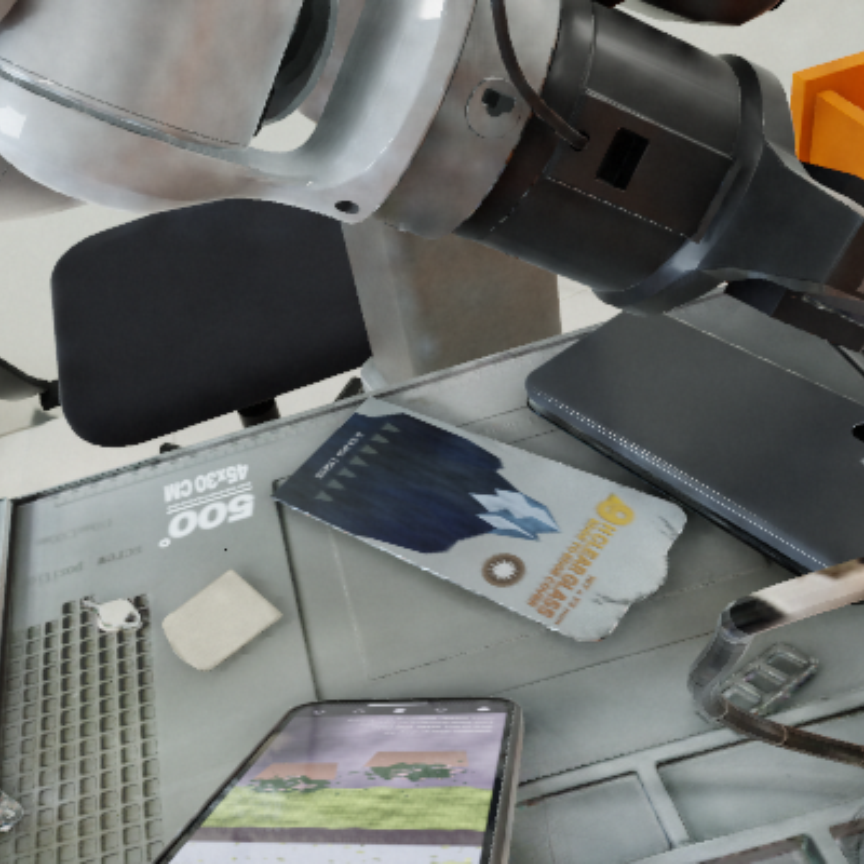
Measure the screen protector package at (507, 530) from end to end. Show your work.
Physical size: about 16.3 cm
Edge pixels: (306, 459), (662, 585)
Apparent size = sqrt((662 - 306)^2 + (585 - 459)^2) = 378 px
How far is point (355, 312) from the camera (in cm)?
105.0
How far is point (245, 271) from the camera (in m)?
1.158
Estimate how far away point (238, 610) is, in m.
0.408
